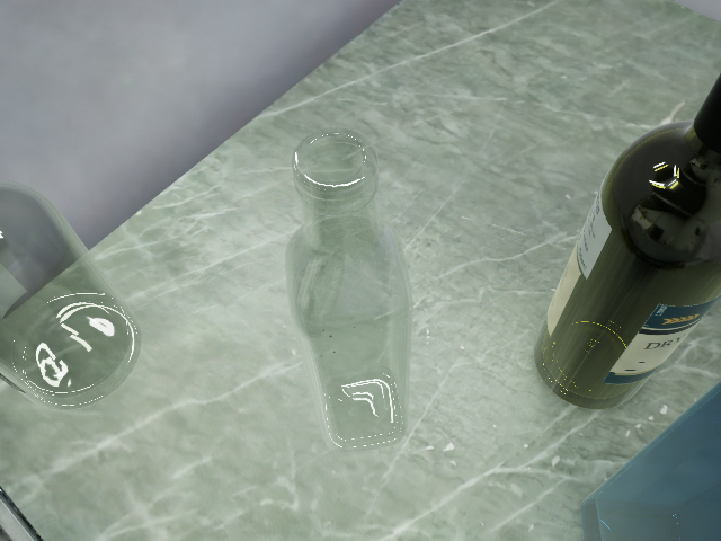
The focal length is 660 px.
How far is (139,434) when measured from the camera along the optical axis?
44.4 cm

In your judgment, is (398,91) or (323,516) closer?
(323,516)

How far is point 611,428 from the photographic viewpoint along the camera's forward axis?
1.421 feet

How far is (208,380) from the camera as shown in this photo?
1.516 ft

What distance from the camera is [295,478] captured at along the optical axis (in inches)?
16.72

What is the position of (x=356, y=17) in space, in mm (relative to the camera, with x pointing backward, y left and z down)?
(-686, 4, -263)

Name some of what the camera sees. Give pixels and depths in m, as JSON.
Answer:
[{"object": "dark green bottle", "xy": [670, 253], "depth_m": 0.281}, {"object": "clear empty glass bottle", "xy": [337, 171], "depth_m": 0.248}]

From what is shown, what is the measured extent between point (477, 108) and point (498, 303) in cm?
19.6

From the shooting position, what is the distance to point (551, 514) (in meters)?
0.41

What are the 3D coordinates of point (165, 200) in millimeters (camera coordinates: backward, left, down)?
(-546, 162, -58)

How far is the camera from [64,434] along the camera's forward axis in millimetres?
446

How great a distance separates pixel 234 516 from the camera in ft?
1.36

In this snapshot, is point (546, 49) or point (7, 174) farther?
point (546, 49)

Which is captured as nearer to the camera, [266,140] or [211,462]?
[211,462]

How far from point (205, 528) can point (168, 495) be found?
33mm

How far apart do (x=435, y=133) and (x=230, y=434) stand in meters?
0.30

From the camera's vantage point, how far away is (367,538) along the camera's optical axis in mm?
404

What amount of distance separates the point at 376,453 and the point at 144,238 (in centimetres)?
25.3
